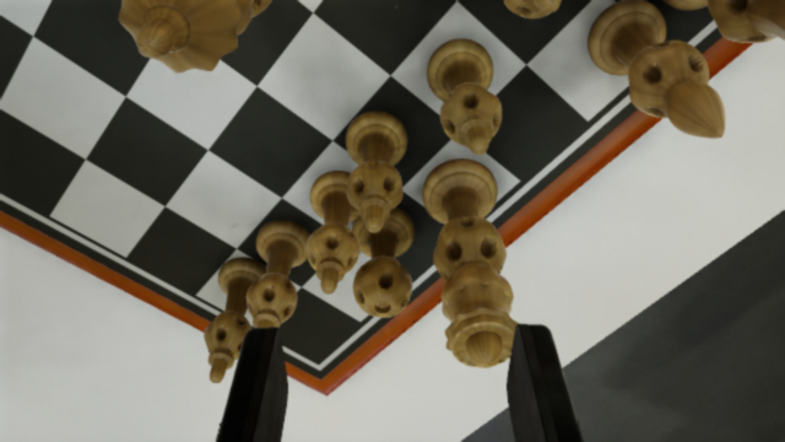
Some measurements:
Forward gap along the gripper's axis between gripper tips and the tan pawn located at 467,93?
Around 10.6 centimeters.

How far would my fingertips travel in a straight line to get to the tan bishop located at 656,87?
Around 12.9 centimeters.

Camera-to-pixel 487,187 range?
Around 27.3 centimeters.

